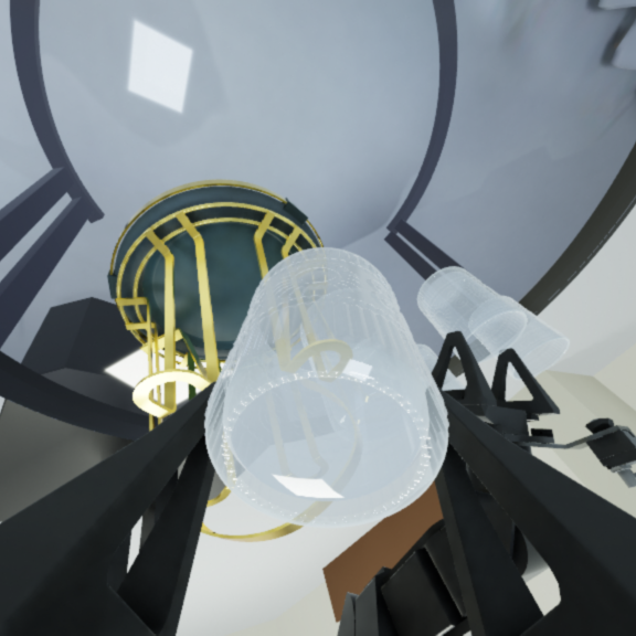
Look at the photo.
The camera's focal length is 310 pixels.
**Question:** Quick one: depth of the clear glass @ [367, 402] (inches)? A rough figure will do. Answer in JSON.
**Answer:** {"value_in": 3}

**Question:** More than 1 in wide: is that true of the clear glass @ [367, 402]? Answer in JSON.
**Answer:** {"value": true}

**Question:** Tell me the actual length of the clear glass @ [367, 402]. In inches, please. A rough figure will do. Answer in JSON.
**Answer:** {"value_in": 4}

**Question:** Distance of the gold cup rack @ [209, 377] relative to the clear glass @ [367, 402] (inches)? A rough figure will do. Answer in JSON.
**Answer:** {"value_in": 4}

